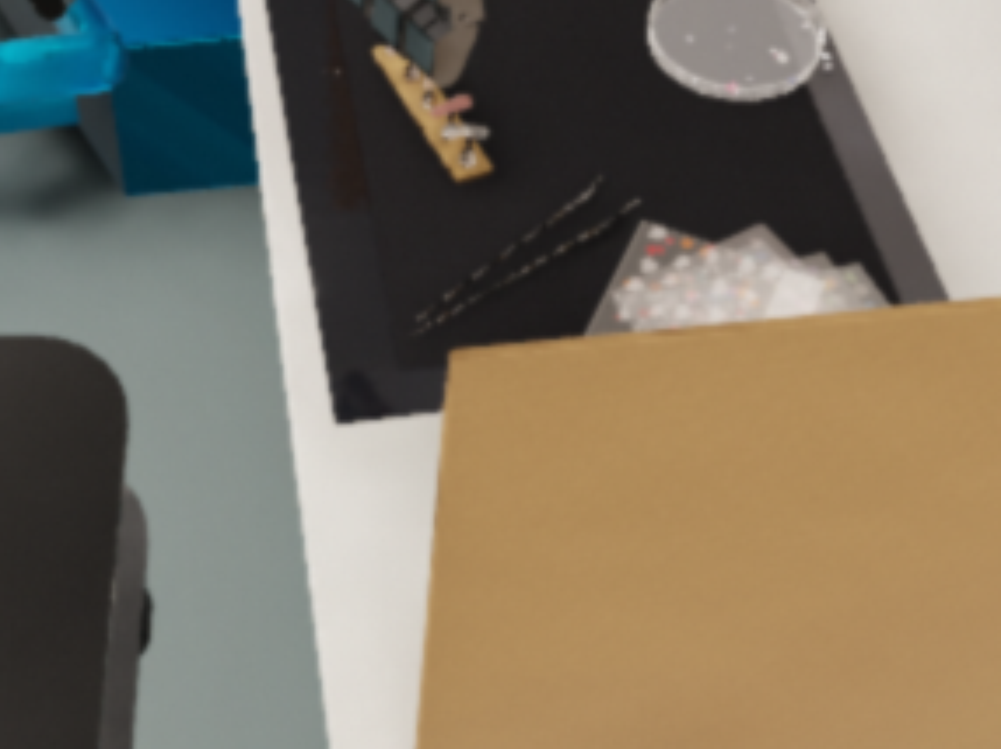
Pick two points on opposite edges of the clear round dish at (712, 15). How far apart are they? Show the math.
Actual span ≈ 10.3 cm
Edges: (648, 35), (825, 35)
Apparent span = 825 − 648 = 177 px
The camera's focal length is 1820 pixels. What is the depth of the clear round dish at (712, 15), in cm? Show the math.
Distance from the camera = focal length × actual span ÷ apparent span = 1820 × 10.3 ÷ 177 = 105.9 cm
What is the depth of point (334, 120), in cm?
104.3
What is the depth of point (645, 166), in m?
1.015
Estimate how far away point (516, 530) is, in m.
0.558
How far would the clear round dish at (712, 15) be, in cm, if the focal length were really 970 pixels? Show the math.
Distance from the camera = focal length × actual span ÷ apparent span = 970 × 10.3 ÷ 177 = 56.4 cm
